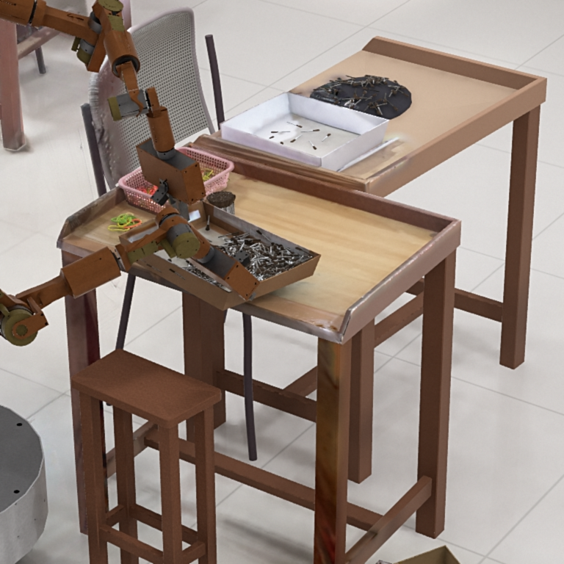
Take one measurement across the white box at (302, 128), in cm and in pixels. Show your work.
Real size ≈ 30.8 cm
Opposite edges: (243, 112), (371, 148)
Size in the image = √((371 − 243)² + (148 − 112)²) = 133 px
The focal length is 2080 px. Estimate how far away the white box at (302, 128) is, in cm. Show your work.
Depth = focal length × real size / size in the image = 2080 × 30.8 / 133 = 481.7 cm
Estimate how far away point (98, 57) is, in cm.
433.9
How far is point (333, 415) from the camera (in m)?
4.081
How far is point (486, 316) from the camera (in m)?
5.275
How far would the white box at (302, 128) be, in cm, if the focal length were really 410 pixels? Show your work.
Depth = focal length × real size / size in the image = 410 × 30.8 / 133 = 94.9 cm
